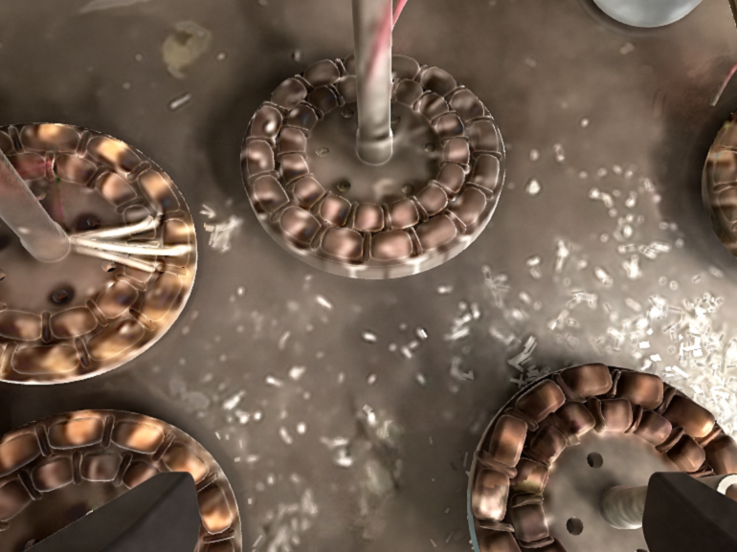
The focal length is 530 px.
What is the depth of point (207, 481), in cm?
26.8
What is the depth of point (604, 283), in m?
0.305
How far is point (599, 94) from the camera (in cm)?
32.3
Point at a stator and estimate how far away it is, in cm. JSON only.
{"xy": [7, 178], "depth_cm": 19.8}
